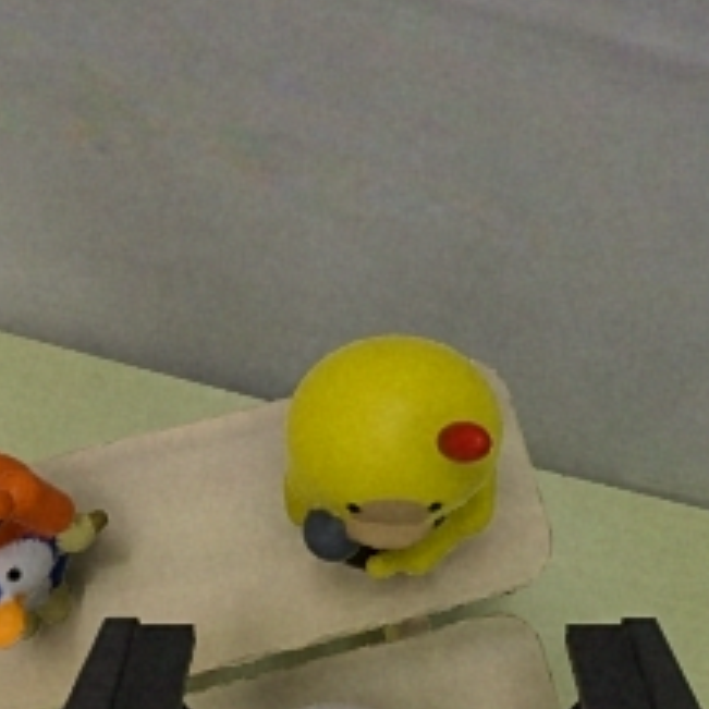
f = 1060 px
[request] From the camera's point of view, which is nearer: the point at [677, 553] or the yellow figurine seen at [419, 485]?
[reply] The yellow figurine seen at [419, 485].
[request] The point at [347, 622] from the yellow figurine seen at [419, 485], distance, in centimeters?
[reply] 5 cm.
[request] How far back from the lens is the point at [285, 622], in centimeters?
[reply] 21 cm.
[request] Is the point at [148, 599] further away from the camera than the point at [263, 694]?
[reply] No.
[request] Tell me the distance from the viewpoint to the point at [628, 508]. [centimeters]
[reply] 37 cm.
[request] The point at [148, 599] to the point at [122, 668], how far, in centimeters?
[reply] 8 cm.
